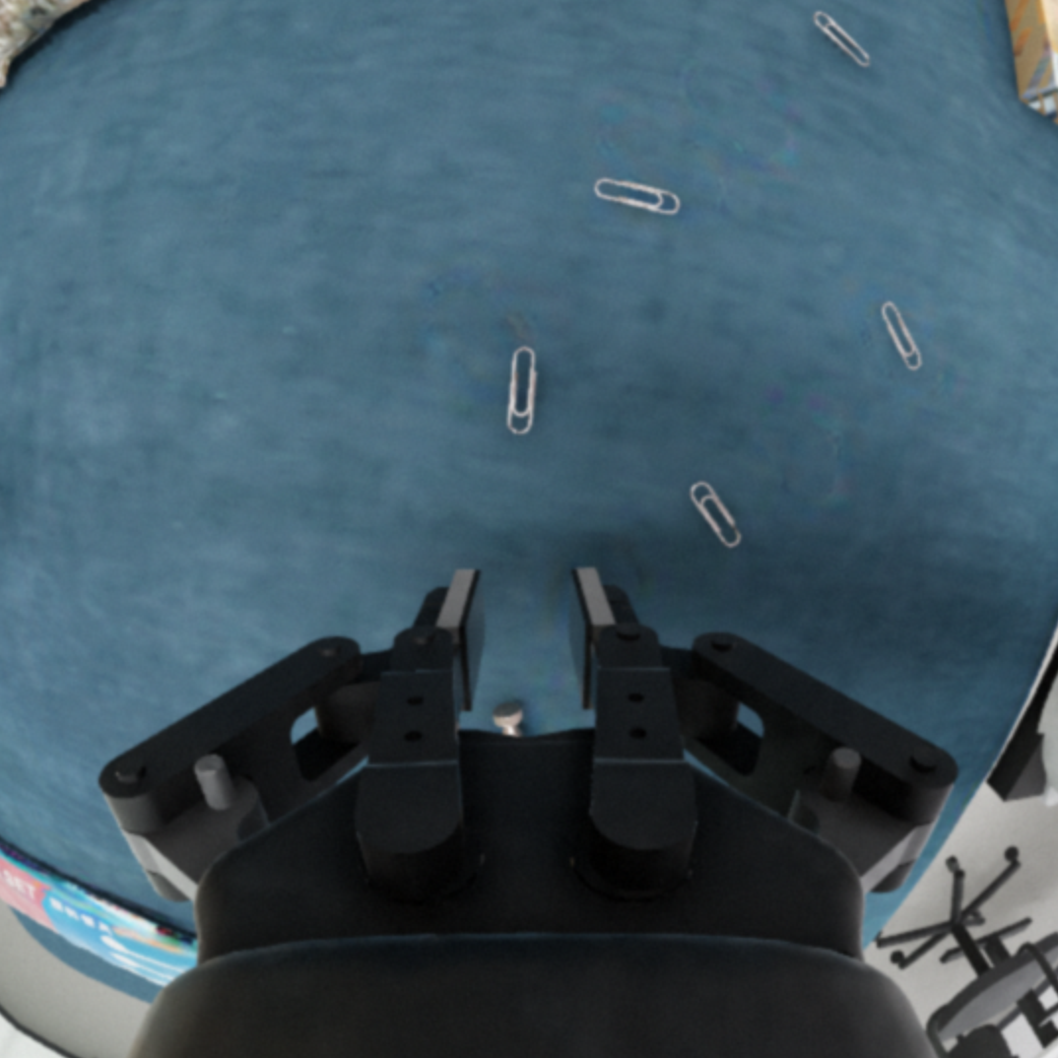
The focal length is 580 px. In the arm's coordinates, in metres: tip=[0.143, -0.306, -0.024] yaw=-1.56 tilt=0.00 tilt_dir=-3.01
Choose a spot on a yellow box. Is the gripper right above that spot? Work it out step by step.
Yellow box: at (1041, 93)
Where the gripper would land: (526, 548)
Offset right in the image ≈ 0.222 m
Offset up in the image ≈ 0.204 m
Image right, in the arm's axes = (cos(yaw), sin(yaw)) = (cos(-1.56), sin(-1.56)) = (0.011, -1.000)
Image up, in the arm's axes = (-sin(yaw), cos(yaw)) = (1.000, 0.011)
Move = offset right × image right + offset up × image up = 0.222 × (0.011, -1.000) + 0.204 × (1.000, 0.011) = (0.206, -0.220) m
New position = tip + move = (0.143, -0.306) + (0.206, -0.220) = (0.349, -0.526) m
Length of the move = √(0.206² + (-0.220)²) = 0.301 m
Lined up (within 0.02 m)? 0.301 ≥ 0.02, so no
